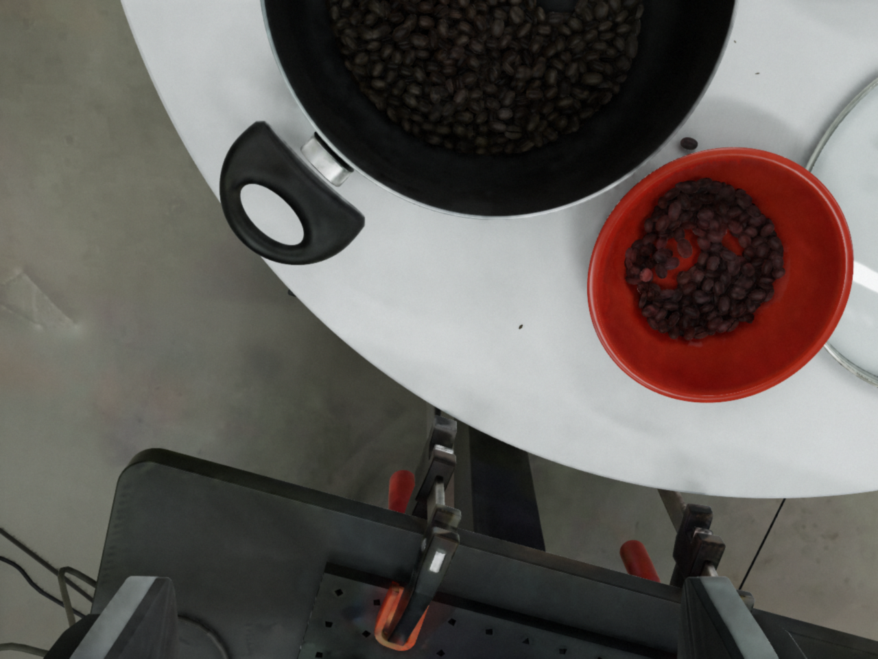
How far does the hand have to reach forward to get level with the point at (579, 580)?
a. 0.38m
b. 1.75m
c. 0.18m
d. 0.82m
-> a.
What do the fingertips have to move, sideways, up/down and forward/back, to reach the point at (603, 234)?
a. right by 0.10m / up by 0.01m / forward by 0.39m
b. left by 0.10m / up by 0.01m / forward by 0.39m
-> a.
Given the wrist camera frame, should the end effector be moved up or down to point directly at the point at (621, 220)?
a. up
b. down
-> a.
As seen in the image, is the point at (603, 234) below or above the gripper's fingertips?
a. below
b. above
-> b.
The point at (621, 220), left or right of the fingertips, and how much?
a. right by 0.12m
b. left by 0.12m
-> a.
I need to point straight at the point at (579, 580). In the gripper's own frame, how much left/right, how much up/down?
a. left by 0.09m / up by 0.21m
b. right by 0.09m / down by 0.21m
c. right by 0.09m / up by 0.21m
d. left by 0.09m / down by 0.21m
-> b.
